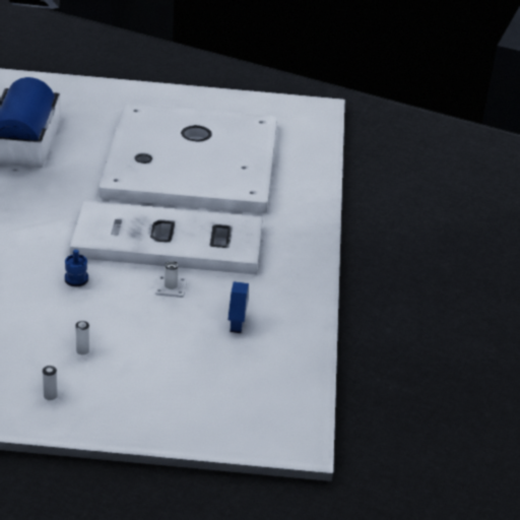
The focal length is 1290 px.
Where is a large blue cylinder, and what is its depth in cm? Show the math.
Location: (15, 116)
Edge pixels: (3, 101), (48, 118)
Size in the image = √((48 - 3)² + (118 - 101)²) = 48 px
True size ≈ 3.3 cm
Distance from the camera = focal length × true size / size in the image = 1290 × 3.3 / 48 = 88.7 cm
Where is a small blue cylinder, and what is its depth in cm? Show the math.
Location: (78, 268)
Edge pixels: (76, 249), (76, 287)
Size in the image = 287 - 249 = 38 px
True size ≈ 2.4 cm
Distance from the camera = focal length × true size / size in the image = 1290 × 2.4 / 38 = 81.5 cm
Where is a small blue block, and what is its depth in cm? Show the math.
Location: (238, 312)
Edge pixels: (235, 333), (241, 282)
Size in the image = √((241 - 235)² + (333 - 282)²) = 51 px
True size ≈ 3.0 cm
Distance from the camera = focal length × true size / size in the image = 1290 × 3.0 / 51 = 75.9 cm
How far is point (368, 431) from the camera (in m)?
0.701
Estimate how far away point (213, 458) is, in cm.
66.8
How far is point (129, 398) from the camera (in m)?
0.700
